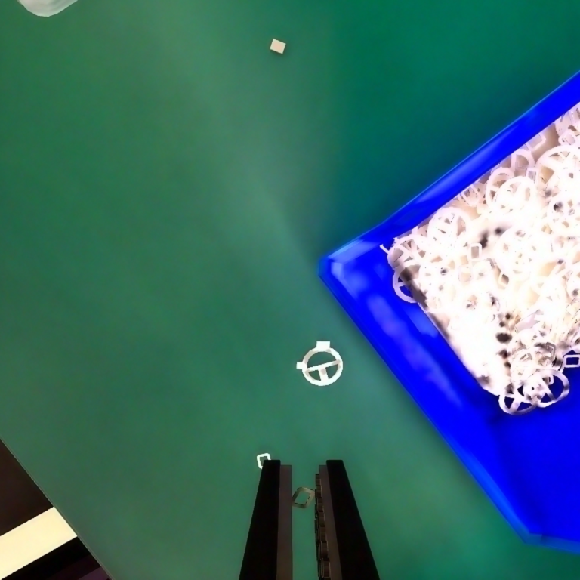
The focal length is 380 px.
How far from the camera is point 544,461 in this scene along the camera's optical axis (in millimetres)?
137

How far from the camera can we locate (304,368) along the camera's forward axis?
155mm

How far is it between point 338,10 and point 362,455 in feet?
0.564

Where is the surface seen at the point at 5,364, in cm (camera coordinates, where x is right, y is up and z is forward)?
(-11.3, -3.0, 15.3)

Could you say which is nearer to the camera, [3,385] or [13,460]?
[3,385]

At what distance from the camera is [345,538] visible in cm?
7.8

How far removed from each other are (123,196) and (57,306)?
0.050 metres

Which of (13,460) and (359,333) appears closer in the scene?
(359,333)

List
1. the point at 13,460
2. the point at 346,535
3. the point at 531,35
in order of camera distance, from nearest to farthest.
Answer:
the point at 346,535 → the point at 531,35 → the point at 13,460

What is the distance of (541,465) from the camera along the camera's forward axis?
0.448 ft

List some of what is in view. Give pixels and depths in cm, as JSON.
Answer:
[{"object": "white ring", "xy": [325, 378], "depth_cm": 15.6}, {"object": "blue bin", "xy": [535, 478], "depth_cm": 13.5}]

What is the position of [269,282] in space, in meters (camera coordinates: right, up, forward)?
(-0.008, 0.003, 0.151)

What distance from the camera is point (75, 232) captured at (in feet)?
0.477

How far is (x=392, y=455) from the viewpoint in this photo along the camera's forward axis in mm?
164

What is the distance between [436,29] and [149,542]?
235 millimetres

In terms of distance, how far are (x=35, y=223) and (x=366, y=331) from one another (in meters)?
0.128

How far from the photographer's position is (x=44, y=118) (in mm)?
139

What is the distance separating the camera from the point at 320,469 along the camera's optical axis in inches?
3.93
